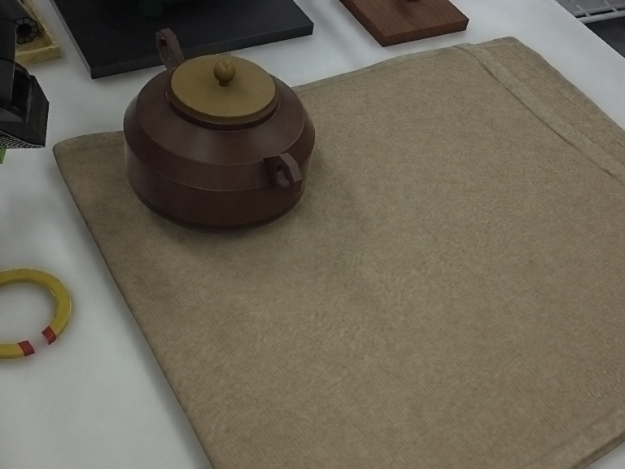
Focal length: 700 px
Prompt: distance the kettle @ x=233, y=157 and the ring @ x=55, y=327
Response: 132 millimeters

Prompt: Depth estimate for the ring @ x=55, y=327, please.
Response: 377 millimeters

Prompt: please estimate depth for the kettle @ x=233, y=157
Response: 390 millimeters

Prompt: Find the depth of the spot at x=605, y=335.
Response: 415 millimeters

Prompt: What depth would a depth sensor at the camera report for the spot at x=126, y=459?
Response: 342 millimeters

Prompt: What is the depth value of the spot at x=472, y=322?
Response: 409 millimeters

